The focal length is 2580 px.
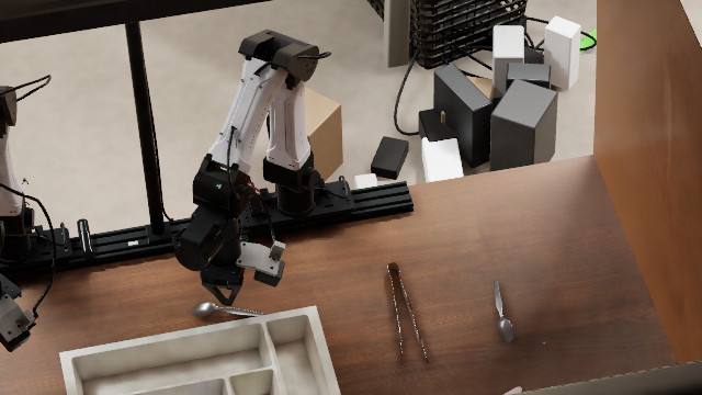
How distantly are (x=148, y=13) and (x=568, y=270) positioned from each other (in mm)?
1621

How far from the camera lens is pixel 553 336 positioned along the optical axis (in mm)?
4335

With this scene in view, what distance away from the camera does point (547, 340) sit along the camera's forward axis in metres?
4.33

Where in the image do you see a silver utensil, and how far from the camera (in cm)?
(505, 325), 433.0 cm

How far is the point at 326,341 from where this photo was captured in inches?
170.74

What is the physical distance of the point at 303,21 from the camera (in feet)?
19.67

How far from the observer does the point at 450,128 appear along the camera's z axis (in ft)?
18.55

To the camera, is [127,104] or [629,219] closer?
[629,219]

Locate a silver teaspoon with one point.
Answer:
(203, 308)

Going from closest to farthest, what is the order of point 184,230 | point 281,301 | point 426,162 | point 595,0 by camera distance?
point 184,230
point 281,301
point 426,162
point 595,0

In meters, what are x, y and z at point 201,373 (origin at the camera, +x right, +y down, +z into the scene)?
(-0.249, 0.293, 4.291)

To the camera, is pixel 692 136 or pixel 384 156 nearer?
pixel 692 136

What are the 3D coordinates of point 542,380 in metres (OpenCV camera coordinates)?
(0.316, 0.302, 4.269)

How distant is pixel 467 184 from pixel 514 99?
973 millimetres

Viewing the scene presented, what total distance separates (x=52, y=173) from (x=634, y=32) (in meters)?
1.91

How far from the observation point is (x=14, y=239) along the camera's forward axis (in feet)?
14.36

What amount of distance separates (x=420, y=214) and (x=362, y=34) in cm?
148.2

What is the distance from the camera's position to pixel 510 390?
4.26 m

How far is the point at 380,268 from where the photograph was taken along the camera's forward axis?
445.0 cm
